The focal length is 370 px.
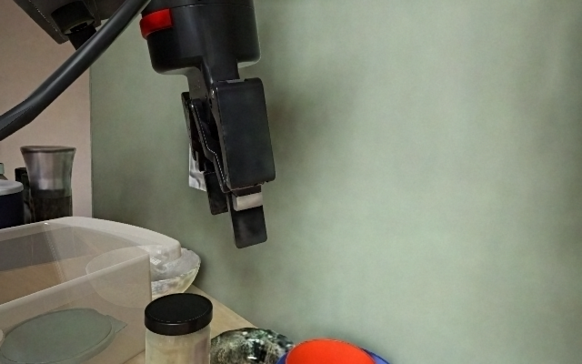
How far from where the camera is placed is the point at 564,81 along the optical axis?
0.738 feet

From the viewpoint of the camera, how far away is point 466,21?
0.860ft

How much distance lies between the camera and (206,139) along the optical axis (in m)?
0.235

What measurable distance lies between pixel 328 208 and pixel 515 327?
0.572 ft

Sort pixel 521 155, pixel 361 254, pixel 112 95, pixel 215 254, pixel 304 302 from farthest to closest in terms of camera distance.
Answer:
pixel 112 95 > pixel 215 254 > pixel 304 302 > pixel 361 254 > pixel 521 155

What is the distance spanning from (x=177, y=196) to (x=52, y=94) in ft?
1.680

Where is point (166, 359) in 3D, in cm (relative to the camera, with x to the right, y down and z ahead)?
(-8.7, 12.5, 26.3)

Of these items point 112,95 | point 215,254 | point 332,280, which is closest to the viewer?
point 332,280

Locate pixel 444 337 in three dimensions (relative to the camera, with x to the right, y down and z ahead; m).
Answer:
(0.118, 0.119, 0.288)

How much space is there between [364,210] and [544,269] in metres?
0.138

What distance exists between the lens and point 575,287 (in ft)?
0.746

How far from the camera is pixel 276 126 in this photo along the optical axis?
16.04 inches

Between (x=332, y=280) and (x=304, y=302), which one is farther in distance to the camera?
(x=304, y=302)

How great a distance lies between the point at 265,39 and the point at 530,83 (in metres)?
0.267

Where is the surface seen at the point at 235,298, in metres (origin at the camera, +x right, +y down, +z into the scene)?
(-0.072, 0.150, 0.484)

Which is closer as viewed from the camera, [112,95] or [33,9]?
[33,9]

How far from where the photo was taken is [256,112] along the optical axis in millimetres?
206

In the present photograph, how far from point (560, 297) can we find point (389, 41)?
21.8cm

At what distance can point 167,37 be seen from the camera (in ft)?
0.733

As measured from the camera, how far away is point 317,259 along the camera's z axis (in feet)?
1.235

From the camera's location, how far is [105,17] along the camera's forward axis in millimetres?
268

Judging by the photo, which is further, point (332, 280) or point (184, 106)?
point (332, 280)

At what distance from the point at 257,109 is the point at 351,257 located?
0.634ft
